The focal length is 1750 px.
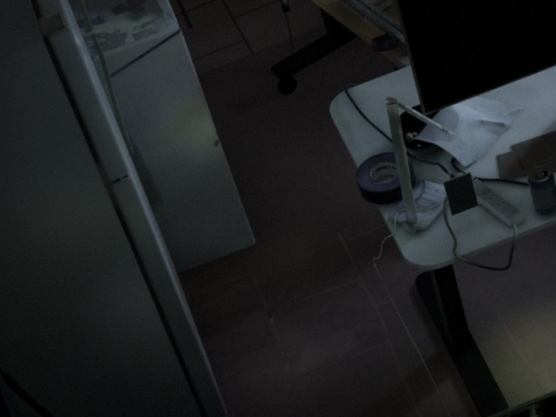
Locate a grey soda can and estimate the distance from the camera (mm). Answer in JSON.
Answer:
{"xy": [544, 192], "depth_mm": 4362}

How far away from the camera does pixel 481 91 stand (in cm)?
407.7

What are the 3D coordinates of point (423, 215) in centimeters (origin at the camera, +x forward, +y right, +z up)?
(451.8, 37.7, -1.8)

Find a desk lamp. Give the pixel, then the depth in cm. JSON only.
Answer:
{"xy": [427, 192], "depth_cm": 457.7}

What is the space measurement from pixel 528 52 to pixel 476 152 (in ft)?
2.106

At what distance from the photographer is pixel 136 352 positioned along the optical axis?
15.940 feet

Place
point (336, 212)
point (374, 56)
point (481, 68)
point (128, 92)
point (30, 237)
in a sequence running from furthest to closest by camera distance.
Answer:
point (374, 56) > point (336, 212) > point (128, 92) > point (30, 237) > point (481, 68)

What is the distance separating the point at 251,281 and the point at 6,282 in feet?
3.964

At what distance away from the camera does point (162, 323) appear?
4.824 metres

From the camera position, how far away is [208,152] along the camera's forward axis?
5451 mm

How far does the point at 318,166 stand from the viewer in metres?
5.942

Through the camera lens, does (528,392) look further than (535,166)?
Yes

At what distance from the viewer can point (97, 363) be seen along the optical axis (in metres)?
4.846

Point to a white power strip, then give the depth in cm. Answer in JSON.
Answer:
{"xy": [504, 208], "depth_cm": 443.1}

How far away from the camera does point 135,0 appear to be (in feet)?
17.371

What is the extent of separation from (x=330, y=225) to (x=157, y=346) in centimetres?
103.7

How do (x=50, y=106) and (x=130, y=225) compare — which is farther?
(x=130, y=225)

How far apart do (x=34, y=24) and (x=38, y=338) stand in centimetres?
94.5

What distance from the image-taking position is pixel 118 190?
4491mm

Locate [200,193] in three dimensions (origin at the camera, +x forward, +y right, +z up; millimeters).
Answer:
(5541, -247, 47)
